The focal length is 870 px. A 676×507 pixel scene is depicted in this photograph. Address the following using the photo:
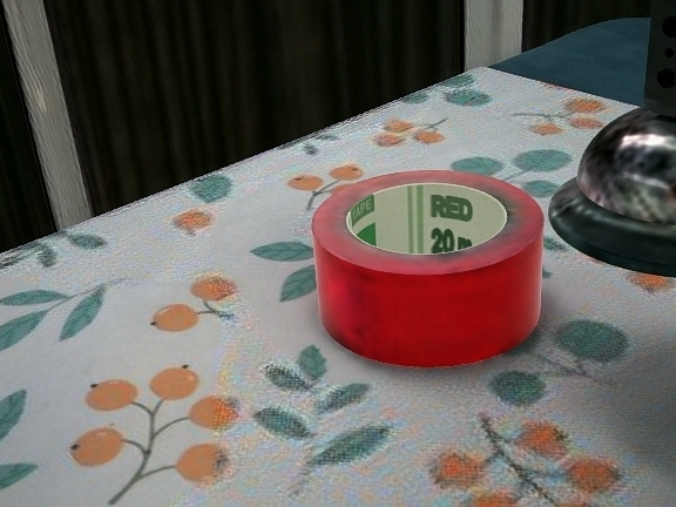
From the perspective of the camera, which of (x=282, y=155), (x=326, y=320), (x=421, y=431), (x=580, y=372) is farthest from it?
(x=282, y=155)

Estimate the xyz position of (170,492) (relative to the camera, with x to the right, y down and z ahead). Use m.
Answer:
(-0.059, 0.084, 0.301)

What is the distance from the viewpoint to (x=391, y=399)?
1.115 feet

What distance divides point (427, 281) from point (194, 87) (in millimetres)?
636

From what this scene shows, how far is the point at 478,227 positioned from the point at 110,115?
25.16 inches

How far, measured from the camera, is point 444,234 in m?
0.418

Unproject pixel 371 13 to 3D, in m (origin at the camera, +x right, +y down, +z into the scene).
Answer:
(0.032, -0.233, 0.844)

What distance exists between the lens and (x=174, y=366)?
0.367m

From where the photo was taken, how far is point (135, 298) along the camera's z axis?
1.373ft

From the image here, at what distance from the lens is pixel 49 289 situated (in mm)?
431

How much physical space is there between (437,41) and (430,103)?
0.229m

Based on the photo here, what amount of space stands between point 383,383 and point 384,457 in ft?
0.143

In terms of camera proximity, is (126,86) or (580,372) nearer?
(580,372)

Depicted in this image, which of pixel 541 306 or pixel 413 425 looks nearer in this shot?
pixel 413 425

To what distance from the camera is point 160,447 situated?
1.055 feet

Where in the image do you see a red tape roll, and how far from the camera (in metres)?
(475, 247), 0.351 metres

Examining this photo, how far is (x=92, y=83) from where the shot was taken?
92.9 cm

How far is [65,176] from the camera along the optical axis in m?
0.993
